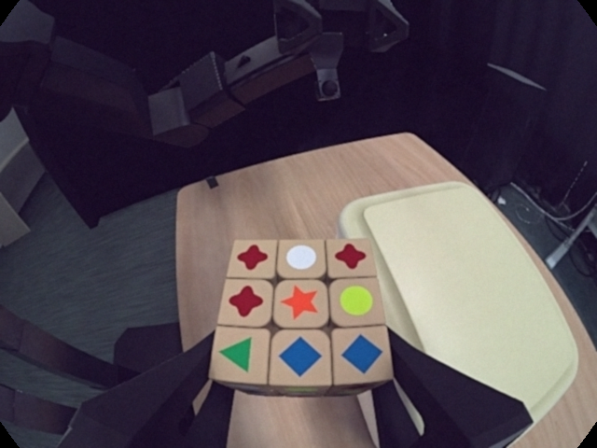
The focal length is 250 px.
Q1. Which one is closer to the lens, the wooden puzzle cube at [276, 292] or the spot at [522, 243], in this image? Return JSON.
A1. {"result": "wooden puzzle cube at [276, 292]"}

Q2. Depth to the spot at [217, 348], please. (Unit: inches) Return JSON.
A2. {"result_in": 2.7}

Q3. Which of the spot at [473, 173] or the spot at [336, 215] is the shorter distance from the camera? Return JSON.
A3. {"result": "spot at [336, 215]"}

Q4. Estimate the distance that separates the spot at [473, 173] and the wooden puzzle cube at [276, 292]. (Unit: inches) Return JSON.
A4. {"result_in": 68.0}

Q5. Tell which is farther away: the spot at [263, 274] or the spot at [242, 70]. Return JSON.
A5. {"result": "spot at [242, 70]"}

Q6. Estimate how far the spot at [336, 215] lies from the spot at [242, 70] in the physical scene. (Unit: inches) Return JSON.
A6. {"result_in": 11.0}

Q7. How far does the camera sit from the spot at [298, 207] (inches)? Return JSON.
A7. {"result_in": 16.6}

